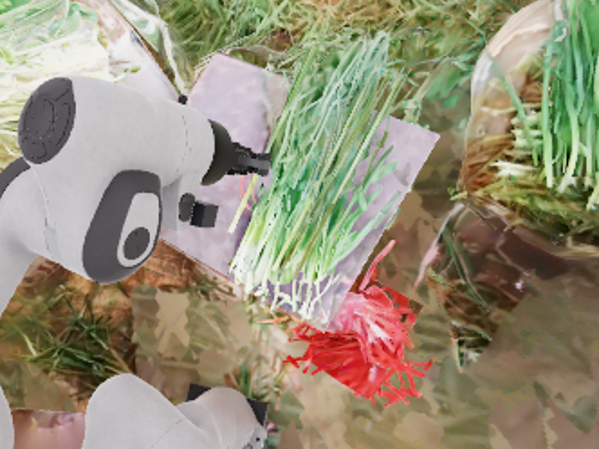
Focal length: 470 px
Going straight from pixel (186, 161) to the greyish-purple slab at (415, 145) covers 46.7 cm.
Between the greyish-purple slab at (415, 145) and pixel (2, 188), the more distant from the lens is the greyish-purple slab at (415, 145).
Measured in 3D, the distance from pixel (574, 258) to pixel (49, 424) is 102.7 cm.
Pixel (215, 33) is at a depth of 114.0 cm.
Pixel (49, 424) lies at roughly 80.7 cm from the camera.
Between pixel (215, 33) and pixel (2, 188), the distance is 84.7 cm.
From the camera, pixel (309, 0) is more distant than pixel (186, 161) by 54.6 cm.
